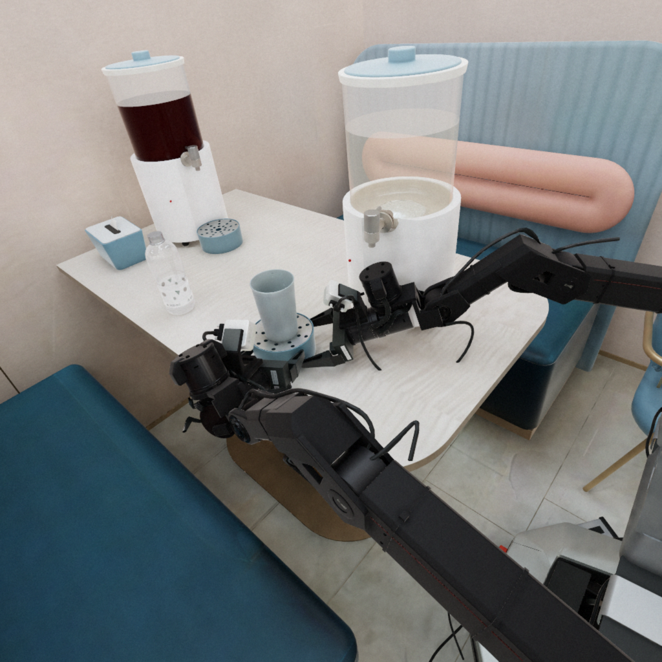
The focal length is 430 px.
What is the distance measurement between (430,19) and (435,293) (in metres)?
1.353

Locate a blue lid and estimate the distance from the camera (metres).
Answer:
(367,74), 0.604 metres

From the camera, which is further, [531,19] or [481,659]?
[531,19]

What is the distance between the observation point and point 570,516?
50.05 inches

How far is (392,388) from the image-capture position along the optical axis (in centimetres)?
73.7

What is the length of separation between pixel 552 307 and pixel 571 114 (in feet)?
1.924

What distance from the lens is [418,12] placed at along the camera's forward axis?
157.2 cm

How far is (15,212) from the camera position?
1110 mm

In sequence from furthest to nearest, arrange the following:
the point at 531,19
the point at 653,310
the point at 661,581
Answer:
the point at 531,19, the point at 653,310, the point at 661,581

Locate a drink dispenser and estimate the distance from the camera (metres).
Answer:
[183,187], 1.130 metres

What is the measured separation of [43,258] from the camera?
3.924 ft

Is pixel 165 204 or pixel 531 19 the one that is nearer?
pixel 165 204

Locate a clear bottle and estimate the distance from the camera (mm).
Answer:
[176, 280], 916 mm

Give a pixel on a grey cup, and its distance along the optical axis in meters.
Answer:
(275, 299), 0.708 meters

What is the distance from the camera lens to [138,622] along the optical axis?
771 millimetres

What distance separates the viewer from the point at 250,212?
1386mm

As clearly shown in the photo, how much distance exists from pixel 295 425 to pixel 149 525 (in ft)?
2.261

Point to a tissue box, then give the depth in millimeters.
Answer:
(119, 260), 1139 millimeters

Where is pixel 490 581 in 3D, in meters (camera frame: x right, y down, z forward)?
(0.126, 0.198, 0.343)

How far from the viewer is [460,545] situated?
0.361 metres

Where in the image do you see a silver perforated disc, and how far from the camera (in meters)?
(267, 346), 0.763 meters

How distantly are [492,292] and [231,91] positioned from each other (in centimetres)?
109.2

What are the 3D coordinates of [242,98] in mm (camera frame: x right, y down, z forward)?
(-297, -782, 1464)
